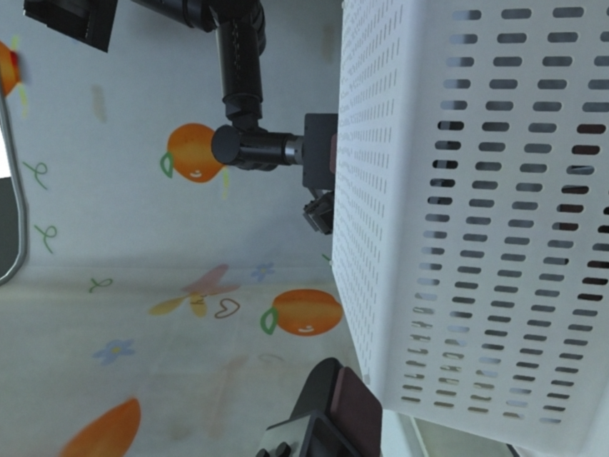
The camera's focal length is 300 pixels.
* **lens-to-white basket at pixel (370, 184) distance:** 174 mm.
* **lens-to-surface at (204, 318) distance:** 656 mm.
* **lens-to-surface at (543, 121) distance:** 115 mm.
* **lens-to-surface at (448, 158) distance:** 125 mm.
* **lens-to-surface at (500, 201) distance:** 125 mm.
